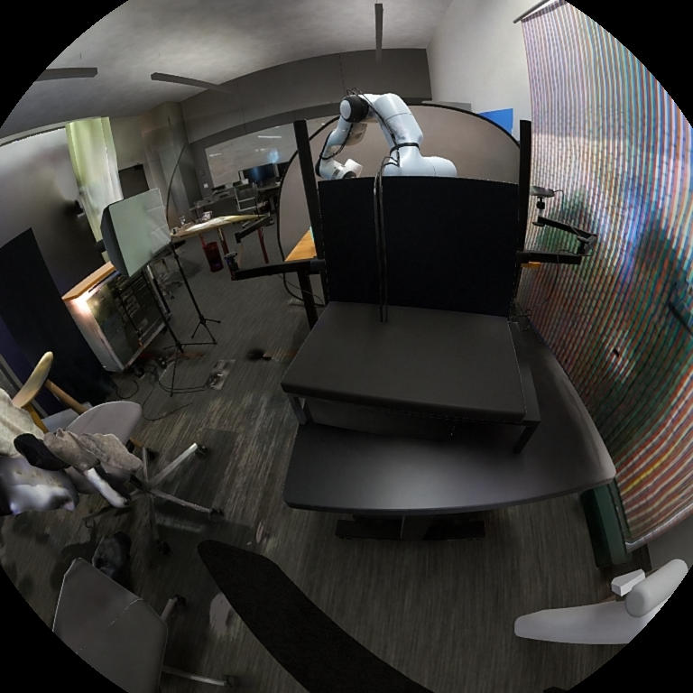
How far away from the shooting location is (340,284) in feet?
2.02

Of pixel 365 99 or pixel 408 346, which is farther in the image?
pixel 365 99

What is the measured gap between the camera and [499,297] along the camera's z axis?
50.9 cm

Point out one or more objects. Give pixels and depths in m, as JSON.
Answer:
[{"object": "softbox light", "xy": [140, 241], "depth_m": 1.256}, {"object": "wooden furniture", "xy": [30, 387], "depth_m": 0.753}]

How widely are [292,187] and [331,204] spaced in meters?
1.56

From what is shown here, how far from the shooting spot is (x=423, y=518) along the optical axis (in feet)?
2.16

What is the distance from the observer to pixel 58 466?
0.42 metres

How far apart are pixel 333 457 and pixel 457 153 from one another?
6.275 ft

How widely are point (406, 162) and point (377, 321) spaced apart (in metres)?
0.46

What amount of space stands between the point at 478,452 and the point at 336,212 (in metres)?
0.55

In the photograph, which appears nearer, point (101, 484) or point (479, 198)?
point (479, 198)

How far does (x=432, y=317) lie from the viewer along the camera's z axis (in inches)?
21.70

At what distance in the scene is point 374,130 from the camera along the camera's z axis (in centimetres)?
145.9

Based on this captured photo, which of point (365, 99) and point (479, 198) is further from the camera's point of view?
point (365, 99)

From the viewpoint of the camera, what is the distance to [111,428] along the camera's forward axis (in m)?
0.84

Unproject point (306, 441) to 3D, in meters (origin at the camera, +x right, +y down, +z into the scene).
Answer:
(-0.078, 0.184, 0.522)

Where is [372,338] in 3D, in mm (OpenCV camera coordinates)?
(48, -14, 522)

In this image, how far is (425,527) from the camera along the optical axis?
722 millimetres
